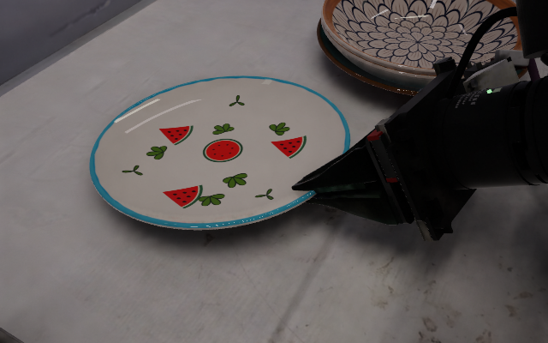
### Less than 20 centimeters from the camera: is that where the point at [185, 123] is? Write 1 for yes and 0 for no.
0

### ok so the point at [511, 86] and the white plate at [231, 141], which one is further away from the camera in this shot
Reply in plain English.
The white plate at [231, 141], by depth.

### Depth difference? the petal plate at [372, 66] vs. the point at [143, 273]. Reply in plain English.
Depth difference is 10.1 centimeters.

### Say the depth of the point at [181, 51]. Reply in plain English.
About 54.8 centimeters.

### Estimate depth: the point at [402, 280]. Reply in plain English.
Around 33.6 centimeters.

### How far off is the point at [211, 317] from whoever took this picture? Reply in plain English.
The depth is 31.8 centimeters.

### How far does the point at [440, 145] lie from the point of view of this shot? Reply in plain English.
Its depth is about 28.4 centimeters.

